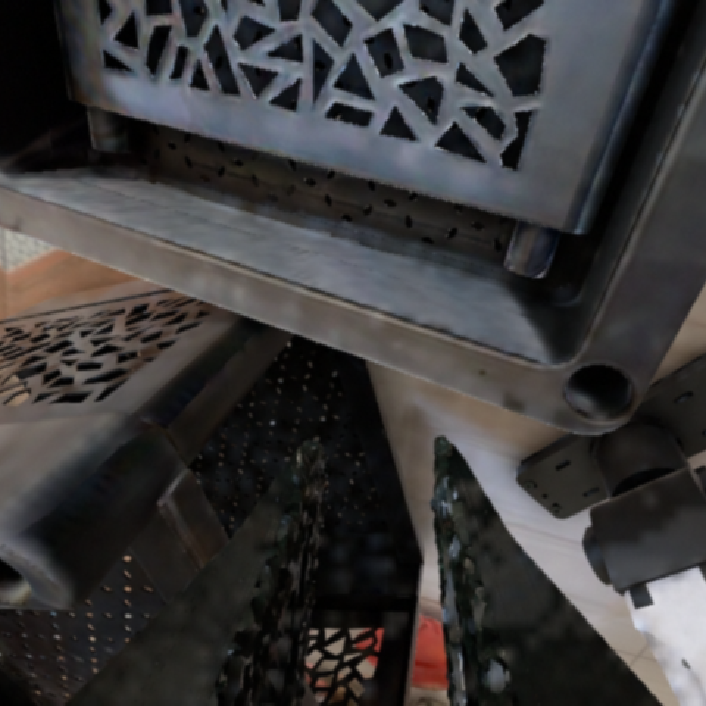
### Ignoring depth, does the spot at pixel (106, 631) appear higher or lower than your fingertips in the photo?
Lower.

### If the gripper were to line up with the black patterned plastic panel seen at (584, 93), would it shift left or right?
Right.

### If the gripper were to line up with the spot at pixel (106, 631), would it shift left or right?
Left.

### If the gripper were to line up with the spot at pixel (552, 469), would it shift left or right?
Right.

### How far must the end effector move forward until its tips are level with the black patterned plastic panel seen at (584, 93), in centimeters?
11.8 cm.

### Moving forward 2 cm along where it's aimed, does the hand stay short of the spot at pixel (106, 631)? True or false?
True.

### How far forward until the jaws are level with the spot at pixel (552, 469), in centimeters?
18.0 cm.

